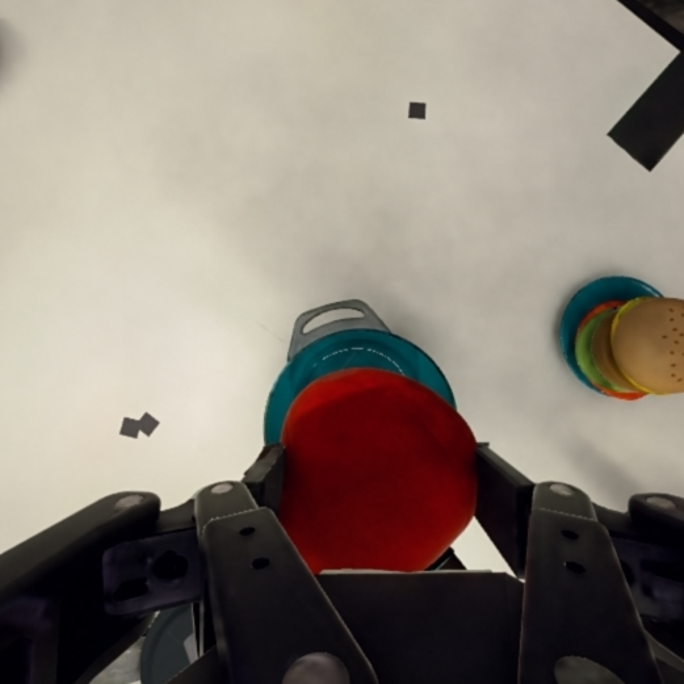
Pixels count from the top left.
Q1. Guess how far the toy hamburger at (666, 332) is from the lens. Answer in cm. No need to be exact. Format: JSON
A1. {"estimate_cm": 21}

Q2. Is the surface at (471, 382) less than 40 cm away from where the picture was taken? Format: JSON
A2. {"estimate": true}

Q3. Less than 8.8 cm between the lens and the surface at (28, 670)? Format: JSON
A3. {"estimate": true}

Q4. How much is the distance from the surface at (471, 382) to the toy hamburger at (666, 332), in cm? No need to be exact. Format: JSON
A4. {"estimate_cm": 13}

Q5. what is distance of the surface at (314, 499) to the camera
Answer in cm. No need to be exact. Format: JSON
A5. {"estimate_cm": 10}

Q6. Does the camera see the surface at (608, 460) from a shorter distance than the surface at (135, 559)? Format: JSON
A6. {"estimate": false}

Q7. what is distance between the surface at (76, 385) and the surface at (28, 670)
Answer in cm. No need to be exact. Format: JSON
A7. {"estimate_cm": 29}

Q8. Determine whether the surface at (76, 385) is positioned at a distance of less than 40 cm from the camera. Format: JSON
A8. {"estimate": true}

